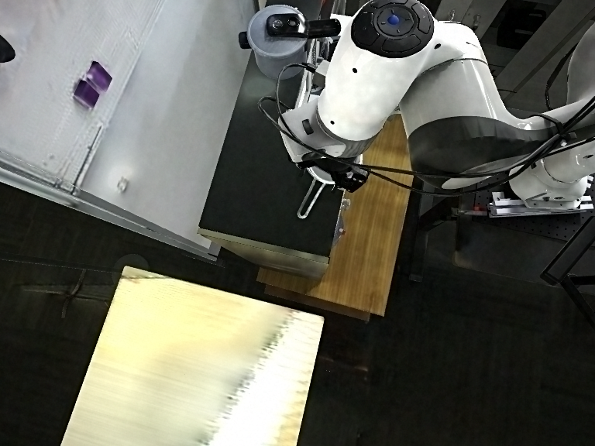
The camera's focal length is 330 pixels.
Which would the camera see as farther away: the purple square block @ (94, 75) or the spot at (443, 7)?
The spot at (443, 7)
What depth does the camera see the silver frying pan @ (325, 176) at?
69.9 cm
Could you estimate how far the spot at (557, 9) is from the camera?
128.7 cm
What's the distance from my viewpoint to the spot at (345, 38)?
30.1 cm
Judging by depth only, is the spot at (505, 210) nearer to the viewer than the spot at (334, 97)?
No
Say how much deeper the spot at (590, 235) sits than the spot at (393, 37).
37.4 cm
